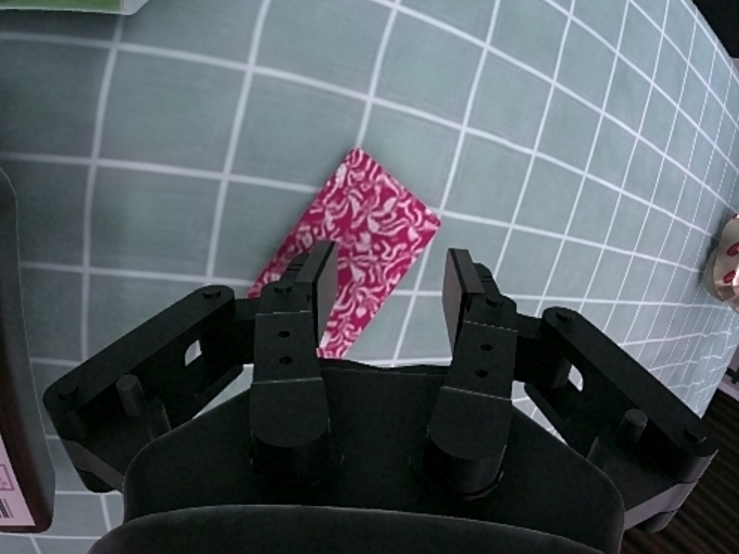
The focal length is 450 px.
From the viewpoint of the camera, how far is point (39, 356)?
137mm

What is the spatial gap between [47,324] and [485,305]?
15.2cm

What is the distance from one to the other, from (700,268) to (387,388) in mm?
448

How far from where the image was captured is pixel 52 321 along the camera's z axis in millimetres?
136

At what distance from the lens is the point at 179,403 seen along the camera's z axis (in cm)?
9.7

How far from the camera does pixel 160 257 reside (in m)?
0.147

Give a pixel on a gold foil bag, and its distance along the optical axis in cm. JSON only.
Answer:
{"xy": [732, 274], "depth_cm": 34.3}

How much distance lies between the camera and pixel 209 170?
0.144m

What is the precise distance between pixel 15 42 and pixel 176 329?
0.109 m

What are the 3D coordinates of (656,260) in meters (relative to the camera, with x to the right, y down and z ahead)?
(0.235, -0.013, 0.313)

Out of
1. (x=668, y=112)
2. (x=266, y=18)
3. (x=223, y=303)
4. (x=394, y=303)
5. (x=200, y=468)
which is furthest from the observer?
(x=668, y=112)

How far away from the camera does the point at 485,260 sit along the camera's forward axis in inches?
8.62

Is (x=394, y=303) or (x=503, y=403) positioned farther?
(x=394, y=303)

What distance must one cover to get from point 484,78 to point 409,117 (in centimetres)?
4.1

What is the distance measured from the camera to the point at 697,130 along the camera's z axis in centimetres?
27.8

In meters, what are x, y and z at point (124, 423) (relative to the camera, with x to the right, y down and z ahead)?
(-0.049, 0.029, 0.077)

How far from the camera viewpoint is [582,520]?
5.4 cm

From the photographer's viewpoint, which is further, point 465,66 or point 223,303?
point 465,66
